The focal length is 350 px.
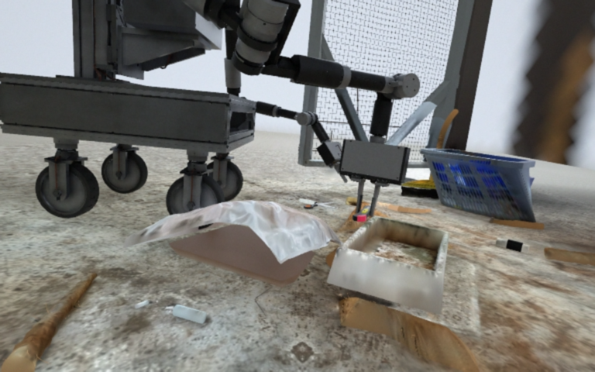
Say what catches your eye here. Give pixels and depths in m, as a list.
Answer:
- brown stick (32,346): 0.445 m
- metal mesh gate (448,88): 1.901 m
- plastic basket (493,191): 1.412 m
- rectangular trough (367,264): 0.726 m

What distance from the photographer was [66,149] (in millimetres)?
937

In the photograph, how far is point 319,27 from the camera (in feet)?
4.960

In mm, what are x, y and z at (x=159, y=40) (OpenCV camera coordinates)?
(-378, -399, 975)

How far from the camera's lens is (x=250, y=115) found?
50.65 inches

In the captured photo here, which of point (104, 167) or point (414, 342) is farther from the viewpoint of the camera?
point (104, 167)

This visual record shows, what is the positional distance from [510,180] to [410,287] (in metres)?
0.880

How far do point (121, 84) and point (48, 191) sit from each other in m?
0.381

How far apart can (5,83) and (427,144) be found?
71.68 inches

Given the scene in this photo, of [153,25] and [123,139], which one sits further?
[153,25]

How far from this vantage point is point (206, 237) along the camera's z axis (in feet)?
2.893

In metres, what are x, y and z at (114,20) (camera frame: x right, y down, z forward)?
(-0.493, -0.445, 0.955)

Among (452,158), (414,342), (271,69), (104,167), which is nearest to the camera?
(414,342)

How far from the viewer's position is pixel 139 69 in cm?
109.1

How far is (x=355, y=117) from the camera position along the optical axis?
5.598 feet

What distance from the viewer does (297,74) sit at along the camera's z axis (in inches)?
25.96

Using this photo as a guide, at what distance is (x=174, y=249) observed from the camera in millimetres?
809

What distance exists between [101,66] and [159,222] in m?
0.515
